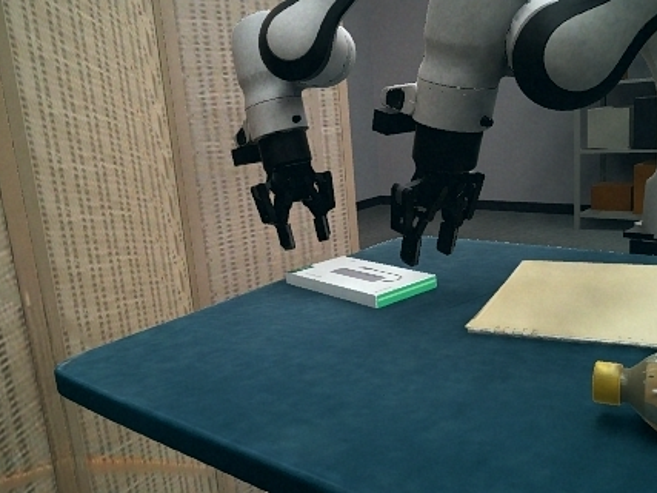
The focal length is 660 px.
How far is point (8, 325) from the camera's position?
838 mm

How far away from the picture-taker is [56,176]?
0.923m

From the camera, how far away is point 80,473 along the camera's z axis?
0.949 metres

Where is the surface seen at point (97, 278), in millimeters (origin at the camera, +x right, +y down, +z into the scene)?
(-358, 49, 1020)

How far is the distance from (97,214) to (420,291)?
51.9cm

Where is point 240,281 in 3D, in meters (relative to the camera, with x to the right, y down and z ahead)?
(-0.197, 0.078, 1.484)

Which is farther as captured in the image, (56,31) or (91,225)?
(91,225)

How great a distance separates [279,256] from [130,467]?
24.10 inches

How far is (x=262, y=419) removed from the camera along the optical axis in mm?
556

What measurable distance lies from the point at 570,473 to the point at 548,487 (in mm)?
23

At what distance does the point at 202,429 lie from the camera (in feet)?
1.798

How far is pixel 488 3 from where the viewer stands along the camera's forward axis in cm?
65.1

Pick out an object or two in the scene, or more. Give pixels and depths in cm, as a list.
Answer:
- notepad (556, 295): 79.3 cm

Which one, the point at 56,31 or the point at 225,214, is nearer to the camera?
the point at 56,31

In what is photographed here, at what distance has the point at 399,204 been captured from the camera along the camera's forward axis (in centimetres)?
74.8

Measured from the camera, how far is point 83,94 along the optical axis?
100.1 centimetres

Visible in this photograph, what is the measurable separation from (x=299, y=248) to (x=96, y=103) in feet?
2.211

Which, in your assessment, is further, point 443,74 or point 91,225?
point 91,225
